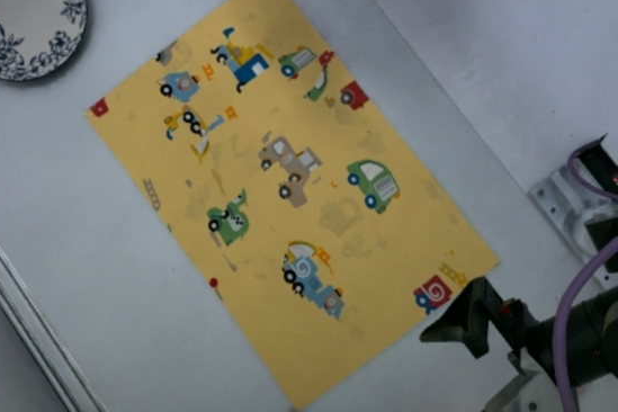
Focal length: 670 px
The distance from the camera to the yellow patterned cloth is 100.1 cm.
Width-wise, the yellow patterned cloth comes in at 36.3 cm.
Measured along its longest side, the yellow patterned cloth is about 56.5 cm.
